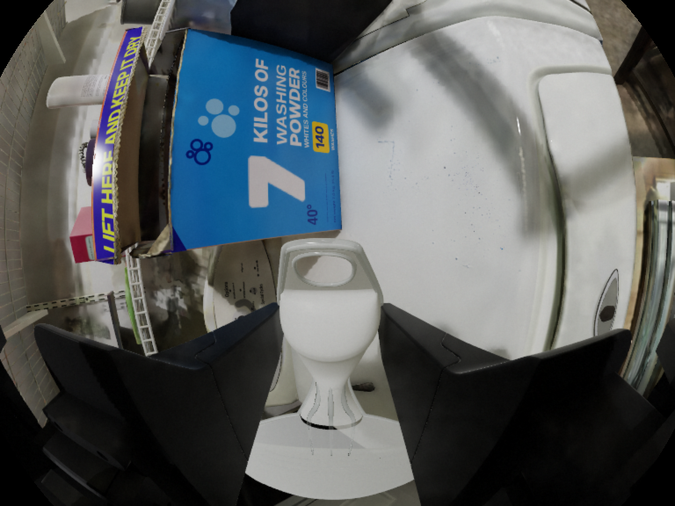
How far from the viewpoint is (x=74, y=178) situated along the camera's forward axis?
17.44 inches

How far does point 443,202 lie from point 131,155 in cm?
41.0

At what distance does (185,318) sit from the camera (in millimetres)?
691

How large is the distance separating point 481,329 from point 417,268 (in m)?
0.104

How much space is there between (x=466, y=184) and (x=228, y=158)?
0.844ft

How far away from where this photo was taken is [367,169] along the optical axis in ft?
1.110

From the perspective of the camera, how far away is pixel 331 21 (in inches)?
10.40

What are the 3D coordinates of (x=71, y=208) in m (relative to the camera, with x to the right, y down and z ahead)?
(-0.729, -0.122, 0.446)

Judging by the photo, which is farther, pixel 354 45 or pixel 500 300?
pixel 354 45

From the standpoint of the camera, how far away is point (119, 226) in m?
0.238

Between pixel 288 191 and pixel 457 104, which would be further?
pixel 288 191

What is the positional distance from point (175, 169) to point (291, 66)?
8.74 inches

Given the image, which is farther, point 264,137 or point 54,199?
point 54,199

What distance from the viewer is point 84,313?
473mm

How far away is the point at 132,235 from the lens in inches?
11.07

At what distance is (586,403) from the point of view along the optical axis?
2.1 cm

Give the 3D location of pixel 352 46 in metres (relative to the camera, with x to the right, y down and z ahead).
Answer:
(0.024, -0.322, 0.321)
